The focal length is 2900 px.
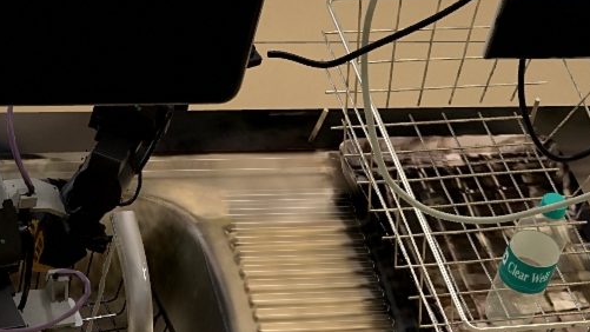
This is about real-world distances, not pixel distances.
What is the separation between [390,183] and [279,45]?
213.4 centimetres

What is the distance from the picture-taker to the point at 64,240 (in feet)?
11.103

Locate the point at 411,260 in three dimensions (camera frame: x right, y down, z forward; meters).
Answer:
(0.141, 0.114, 3.495)

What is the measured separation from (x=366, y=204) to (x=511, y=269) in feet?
0.935

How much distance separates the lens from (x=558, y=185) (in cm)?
364.7

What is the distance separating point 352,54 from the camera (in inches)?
108.38

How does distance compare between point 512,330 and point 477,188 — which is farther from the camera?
point 477,188

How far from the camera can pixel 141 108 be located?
330.4cm

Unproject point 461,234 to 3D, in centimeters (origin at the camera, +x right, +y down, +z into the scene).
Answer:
(20.3, 8.4, 354.5)

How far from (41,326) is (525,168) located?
83.9 cm

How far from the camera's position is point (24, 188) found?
331.6cm

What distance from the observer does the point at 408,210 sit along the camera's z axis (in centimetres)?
348.2

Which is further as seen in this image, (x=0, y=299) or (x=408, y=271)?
(x=408, y=271)

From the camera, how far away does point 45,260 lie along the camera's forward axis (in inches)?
133.30

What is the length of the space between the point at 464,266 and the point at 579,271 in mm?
149

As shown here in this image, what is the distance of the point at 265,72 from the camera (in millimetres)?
5008
